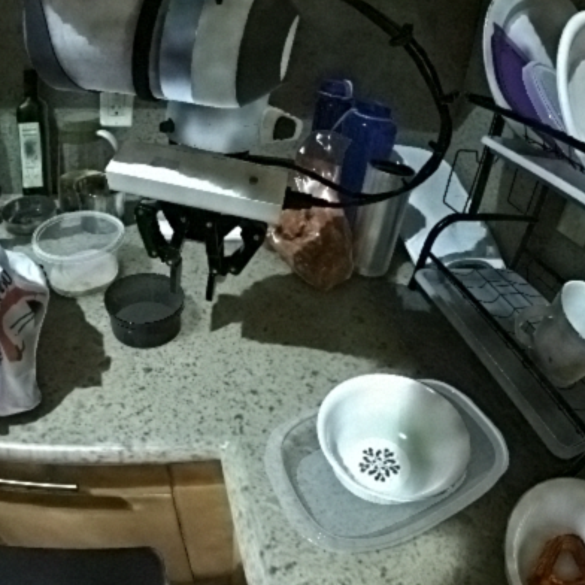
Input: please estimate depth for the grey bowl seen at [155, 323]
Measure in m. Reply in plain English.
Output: Roughly 0.470 m from the viewpoint.
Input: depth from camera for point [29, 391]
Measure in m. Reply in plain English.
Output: Depth: 0.380 m.
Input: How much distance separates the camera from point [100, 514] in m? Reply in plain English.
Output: 0.505 m.
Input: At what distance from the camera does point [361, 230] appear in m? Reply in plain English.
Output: About 0.661 m from the camera.
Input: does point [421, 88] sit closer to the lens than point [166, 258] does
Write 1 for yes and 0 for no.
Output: 0
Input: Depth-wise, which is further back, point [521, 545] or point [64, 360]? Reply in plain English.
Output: I'd go with point [64, 360].
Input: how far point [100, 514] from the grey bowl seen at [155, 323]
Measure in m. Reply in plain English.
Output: Approximately 0.315 m.
